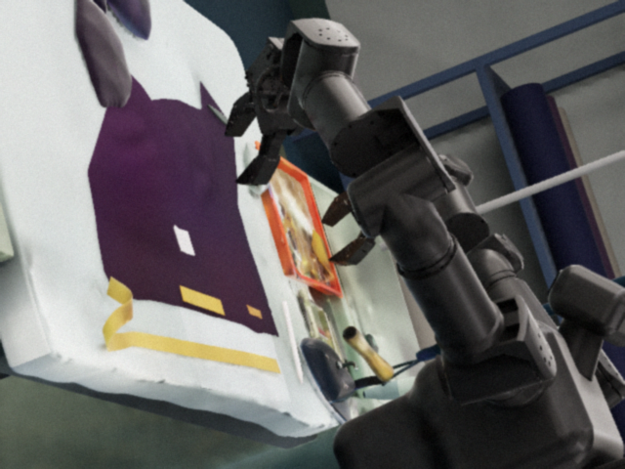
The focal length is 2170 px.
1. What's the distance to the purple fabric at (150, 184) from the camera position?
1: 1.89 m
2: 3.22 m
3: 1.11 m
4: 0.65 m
2
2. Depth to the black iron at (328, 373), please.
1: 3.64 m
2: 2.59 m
1
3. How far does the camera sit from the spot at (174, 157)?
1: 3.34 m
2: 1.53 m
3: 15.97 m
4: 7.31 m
1
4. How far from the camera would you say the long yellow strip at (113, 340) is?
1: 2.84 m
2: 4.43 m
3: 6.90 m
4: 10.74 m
1
